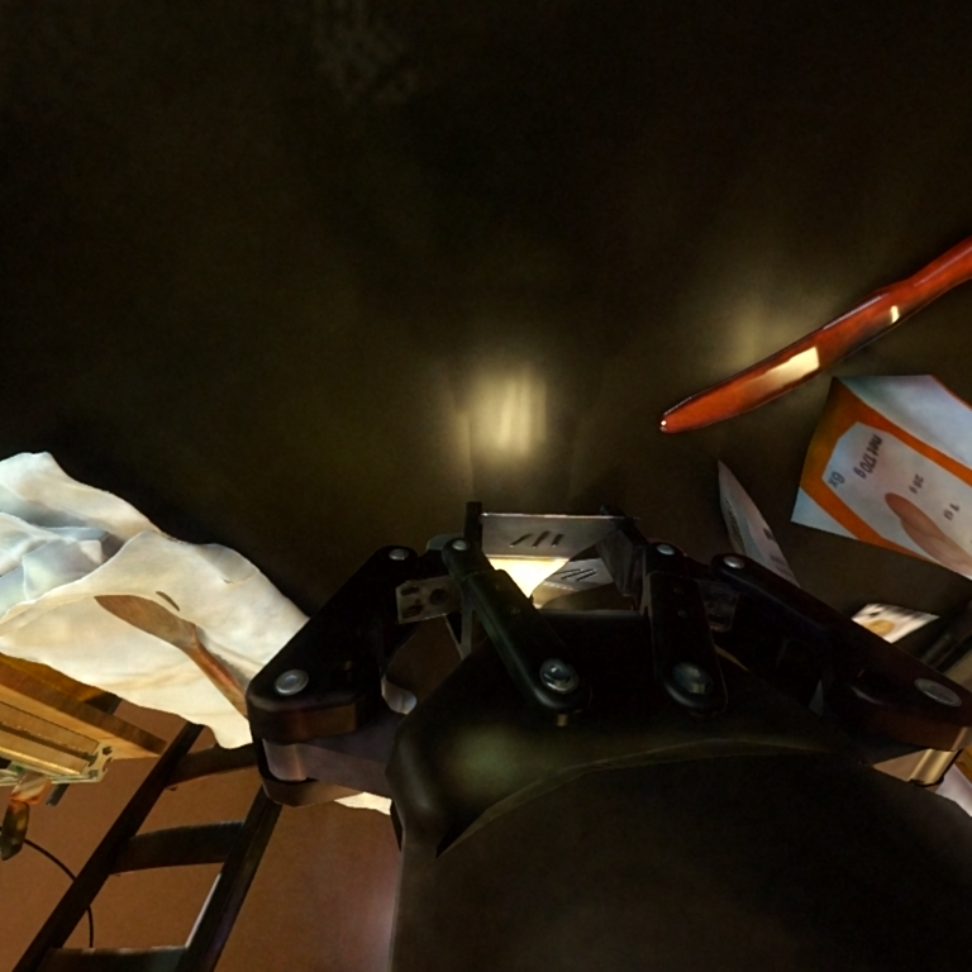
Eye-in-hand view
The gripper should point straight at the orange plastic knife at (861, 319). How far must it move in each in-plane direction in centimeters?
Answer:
right: 12.7 cm, up: 8.3 cm
